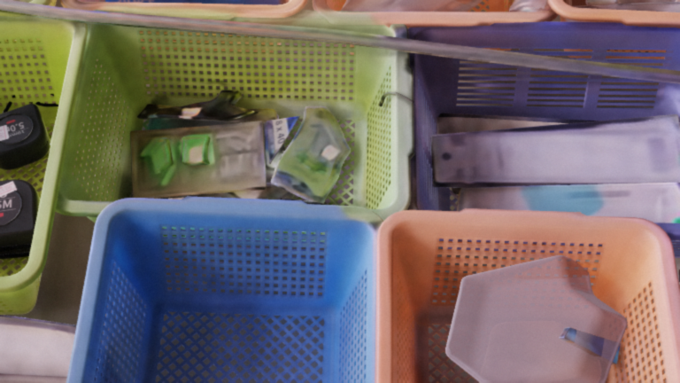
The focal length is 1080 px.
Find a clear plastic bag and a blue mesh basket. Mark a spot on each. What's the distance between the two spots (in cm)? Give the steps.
Clear plastic bag: at (295, 168), depth ~ 122.4 cm
Blue mesh basket: at (121, 238), depth ~ 106.9 cm
Offset in the image plane ~ 18.2 cm
Depth offset = 122.4 - 106.9 = 15.5 cm
Total distance = sqrt(offset in the image plane**2 + depth offset**2) = sqrt(18.2**2 + 15.5**2) = 23.9 cm
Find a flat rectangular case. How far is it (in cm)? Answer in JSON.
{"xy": [584, 160], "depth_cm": 121.9}
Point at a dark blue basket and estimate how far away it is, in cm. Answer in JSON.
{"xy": [434, 71], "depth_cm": 125.6}
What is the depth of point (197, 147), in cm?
123.7
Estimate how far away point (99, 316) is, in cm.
99.9
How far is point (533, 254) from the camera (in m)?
1.079
